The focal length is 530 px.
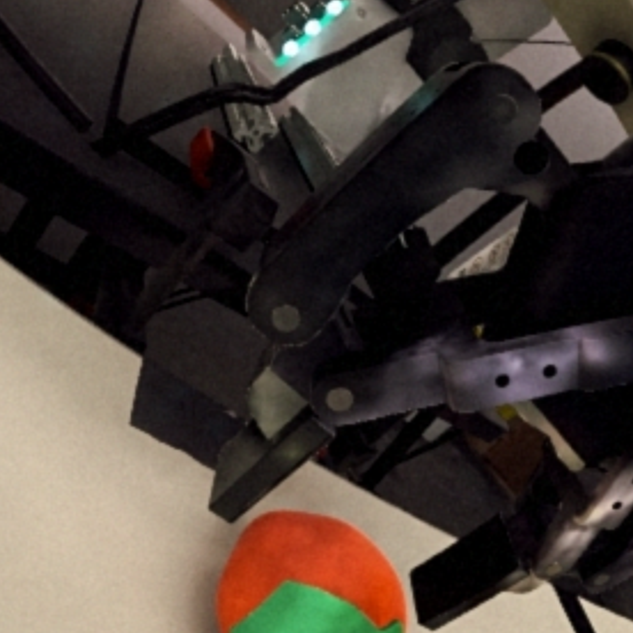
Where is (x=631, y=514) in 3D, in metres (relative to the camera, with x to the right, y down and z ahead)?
(0.090, 0.057, 0.127)

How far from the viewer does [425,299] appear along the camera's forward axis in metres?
0.112

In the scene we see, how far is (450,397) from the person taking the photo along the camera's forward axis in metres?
0.093

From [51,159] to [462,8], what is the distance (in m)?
0.303

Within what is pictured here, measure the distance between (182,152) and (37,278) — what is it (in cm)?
122.8

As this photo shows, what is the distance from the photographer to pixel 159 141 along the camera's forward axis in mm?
278

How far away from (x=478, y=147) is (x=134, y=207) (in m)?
0.201

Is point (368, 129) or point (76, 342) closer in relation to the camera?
point (76, 342)

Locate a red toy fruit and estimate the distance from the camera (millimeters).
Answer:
[322, 631], 104 millimeters

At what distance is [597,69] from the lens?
14.1 centimetres

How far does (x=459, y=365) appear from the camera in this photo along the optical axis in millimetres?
88

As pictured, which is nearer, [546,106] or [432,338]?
[432,338]

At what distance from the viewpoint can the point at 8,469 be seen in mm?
117

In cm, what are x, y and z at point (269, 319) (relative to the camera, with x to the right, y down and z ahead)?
(-0.8, 0.0, 9.1)

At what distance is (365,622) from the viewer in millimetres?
106

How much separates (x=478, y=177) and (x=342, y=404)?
0.154ft

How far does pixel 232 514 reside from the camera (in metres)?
0.115

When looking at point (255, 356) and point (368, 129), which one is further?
point (255, 356)
